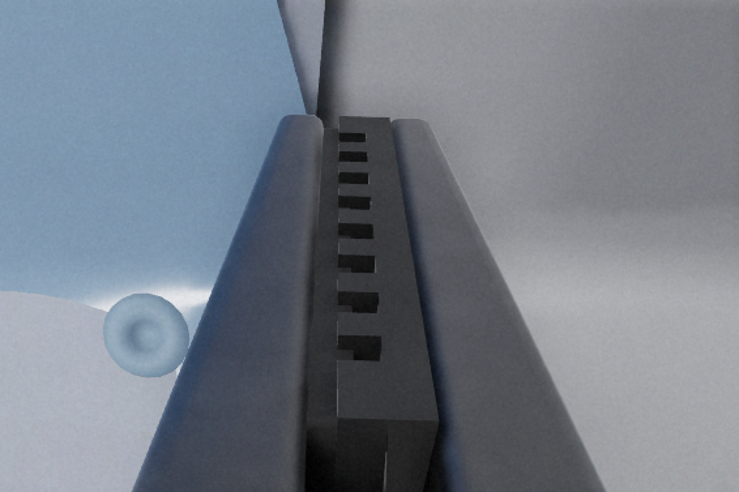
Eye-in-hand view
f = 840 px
What distance is point column 615, row 469 from the camera at? In cm, please.
10.7

Work out how the tool tip must move in its own frame to touch point column 657, row 78. In cm, please. Positive means right and down and forward.
[+3.6, -0.6, +3.2]

How far up or down in the gripper frame must the TCP shift to be aligned with point column 615, row 469? In cm, please. Use signs: + is down.
+4.0

